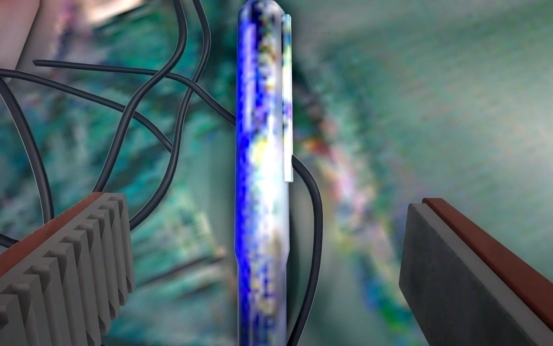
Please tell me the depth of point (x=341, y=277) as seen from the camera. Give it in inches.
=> About 4.6 in
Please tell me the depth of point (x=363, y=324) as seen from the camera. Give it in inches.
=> About 4.6 in
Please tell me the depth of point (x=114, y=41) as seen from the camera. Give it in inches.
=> About 5.1 in
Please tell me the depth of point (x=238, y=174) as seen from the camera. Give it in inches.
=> About 4.4 in
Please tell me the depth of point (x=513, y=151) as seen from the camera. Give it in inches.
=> About 4.9 in
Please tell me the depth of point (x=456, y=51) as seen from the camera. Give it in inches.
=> About 5.1 in
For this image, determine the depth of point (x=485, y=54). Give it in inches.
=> About 5.1 in
